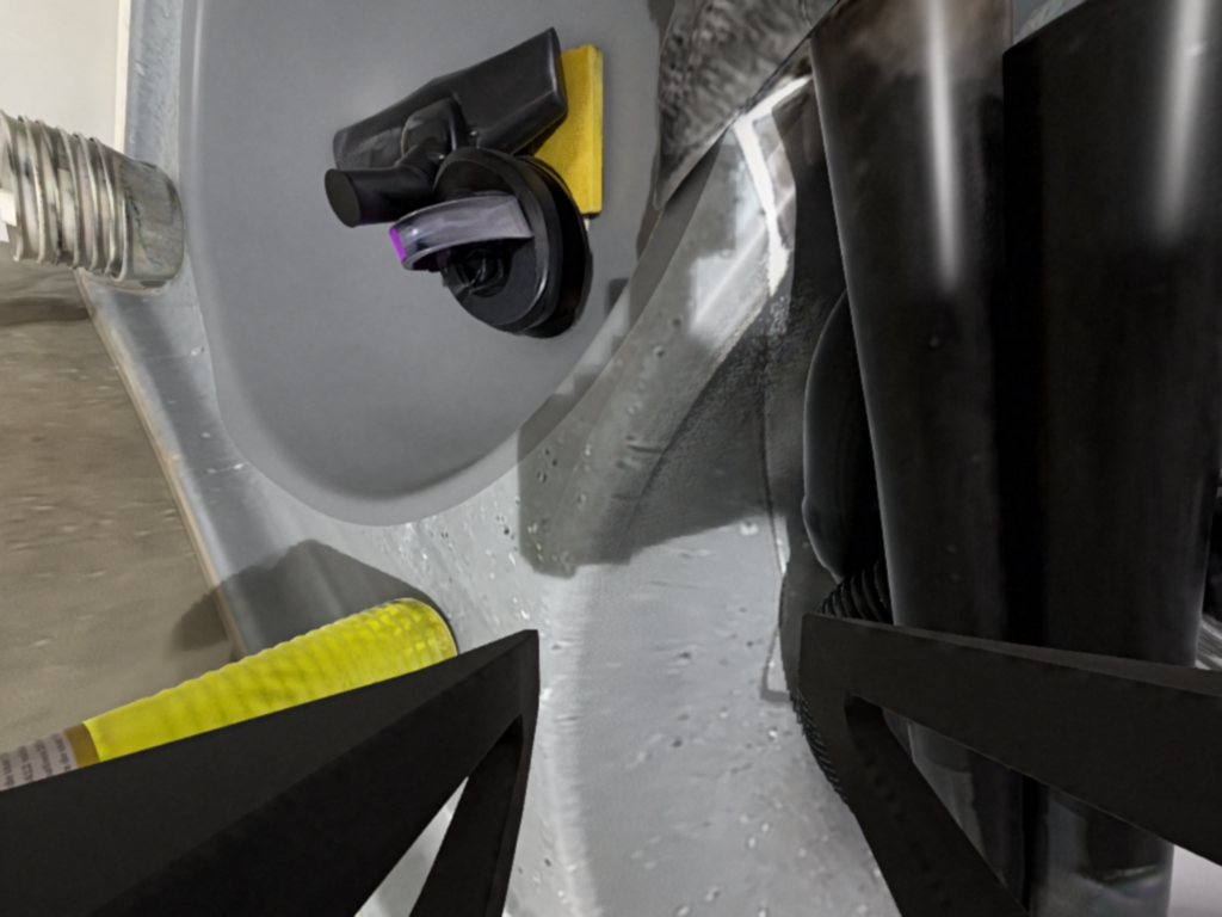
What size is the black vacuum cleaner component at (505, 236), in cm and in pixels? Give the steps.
Actual size: about 14.6 cm
Opposite edges: (433, 186), (585, 293)
Size in pixels = sqrt((585 - 433)^2 + (293 - 186)^2) = 186 px
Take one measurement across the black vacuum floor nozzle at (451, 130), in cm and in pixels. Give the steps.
Actual size: about 20.8 cm
Opposite edges: (328, 199), (563, 69)
Size in pixels = sqrt((563 - 328)^2 + (199 - 69)^2) = 269 px
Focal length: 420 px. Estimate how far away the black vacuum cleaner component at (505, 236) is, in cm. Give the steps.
Distance = focal length * actual size / size in pixels = 420 * 14.6 / 186 = 33.0 cm
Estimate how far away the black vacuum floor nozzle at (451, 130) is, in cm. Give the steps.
Distance = focal length * actual size / size in pixels = 420 * 20.8 / 269 = 32.5 cm
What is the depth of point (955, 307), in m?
0.09
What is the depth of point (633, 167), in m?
0.35
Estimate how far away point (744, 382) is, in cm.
17.3
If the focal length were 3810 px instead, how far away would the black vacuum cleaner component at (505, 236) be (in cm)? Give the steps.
Distance = focal length * actual size / size in pixels = 3810 * 14.6 / 186 = 299.1 cm
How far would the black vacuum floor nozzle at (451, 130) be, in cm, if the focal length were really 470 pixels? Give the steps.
Distance = focal length * actual size / size in pixels = 470 * 20.8 / 269 = 36.3 cm
